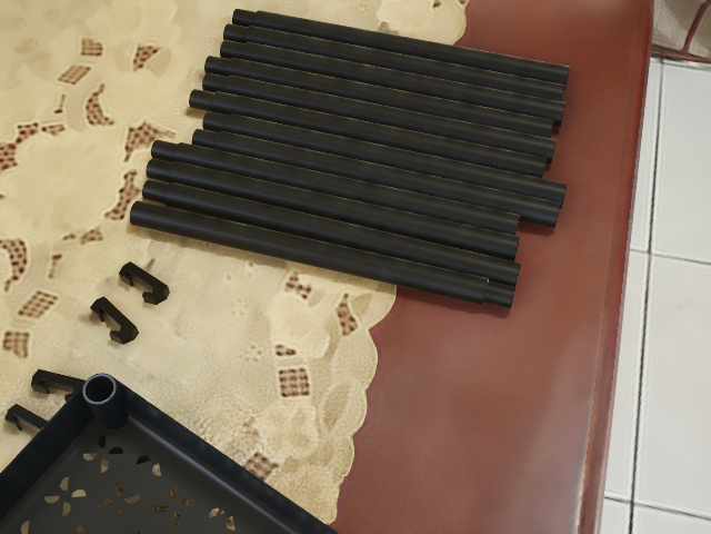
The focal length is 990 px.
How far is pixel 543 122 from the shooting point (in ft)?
2.175

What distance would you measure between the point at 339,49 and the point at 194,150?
5.18 inches

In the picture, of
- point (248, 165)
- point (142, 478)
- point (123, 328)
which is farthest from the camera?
point (248, 165)

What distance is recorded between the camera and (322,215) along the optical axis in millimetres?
634

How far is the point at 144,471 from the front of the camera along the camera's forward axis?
52.2 cm

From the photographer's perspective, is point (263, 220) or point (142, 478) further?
point (263, 220)

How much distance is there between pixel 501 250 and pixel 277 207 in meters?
0.144

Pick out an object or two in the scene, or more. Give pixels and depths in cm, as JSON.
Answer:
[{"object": "black leg", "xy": [296, 248], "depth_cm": 61.4}]

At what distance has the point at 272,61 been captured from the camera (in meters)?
0.705

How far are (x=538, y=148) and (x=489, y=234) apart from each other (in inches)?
3.09

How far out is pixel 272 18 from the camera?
2.374ft

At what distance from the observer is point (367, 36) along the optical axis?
28.02 inches

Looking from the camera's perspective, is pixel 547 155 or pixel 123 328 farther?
pixel 547 155

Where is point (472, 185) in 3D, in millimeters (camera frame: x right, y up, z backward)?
(75, 53, -638)

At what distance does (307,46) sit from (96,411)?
0.319m

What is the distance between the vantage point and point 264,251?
2.034 ft

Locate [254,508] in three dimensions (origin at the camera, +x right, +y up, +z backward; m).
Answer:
(-0.052, -0.124, -0.509)

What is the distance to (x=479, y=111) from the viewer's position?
0.670m
